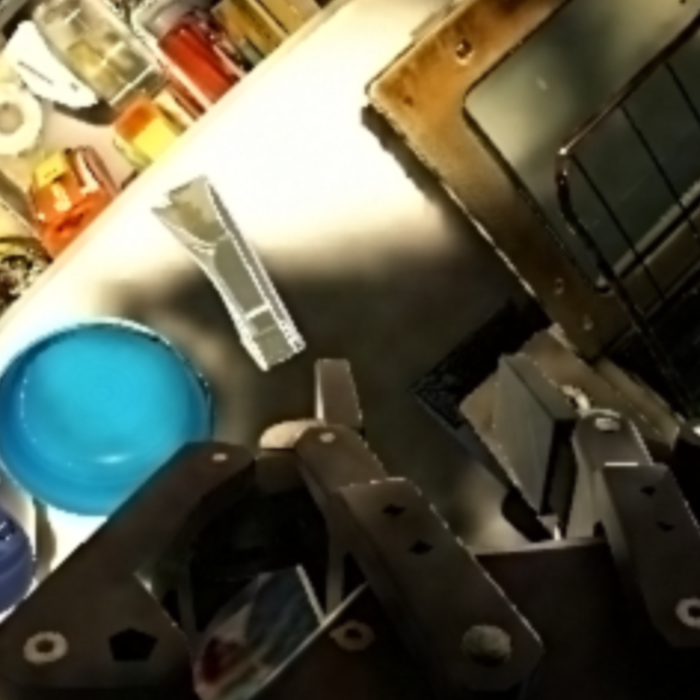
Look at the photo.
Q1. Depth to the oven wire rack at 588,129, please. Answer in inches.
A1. 9.9 inches

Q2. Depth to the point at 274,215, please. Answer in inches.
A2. 14.7 inches

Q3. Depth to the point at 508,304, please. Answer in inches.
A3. 17.1 inches

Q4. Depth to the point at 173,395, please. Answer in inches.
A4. 15.5 inches

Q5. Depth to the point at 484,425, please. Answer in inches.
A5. 15.5 inches

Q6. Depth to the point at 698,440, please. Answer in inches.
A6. 4.8 inches

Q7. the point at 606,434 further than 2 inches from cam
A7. yes

